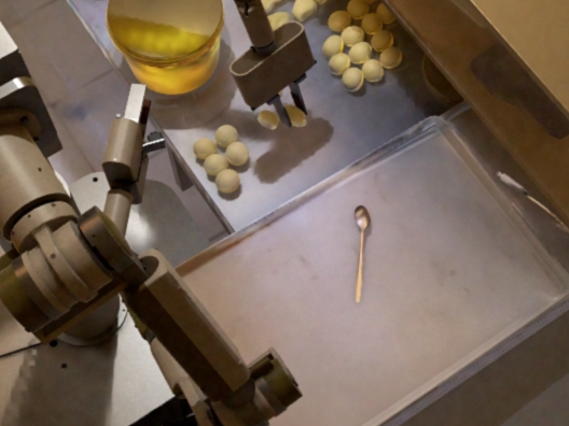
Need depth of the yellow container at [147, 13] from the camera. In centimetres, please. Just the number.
197
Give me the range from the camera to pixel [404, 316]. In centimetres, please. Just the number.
178
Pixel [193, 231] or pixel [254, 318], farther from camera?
pixel [193, 231]
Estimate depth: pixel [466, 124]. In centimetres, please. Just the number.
194
